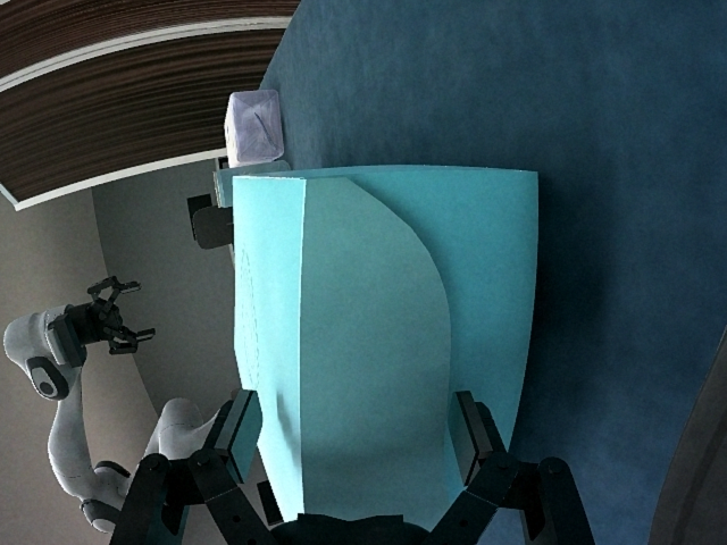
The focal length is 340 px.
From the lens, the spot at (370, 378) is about 110 millimeters away.
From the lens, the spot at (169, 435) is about 583 millimeters away.
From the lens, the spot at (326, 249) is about 91 millimeters away.
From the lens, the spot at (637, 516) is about 93 millimeters away.
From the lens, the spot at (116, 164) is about 1004 millimeters away.
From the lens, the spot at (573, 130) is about 107 millimeters away.
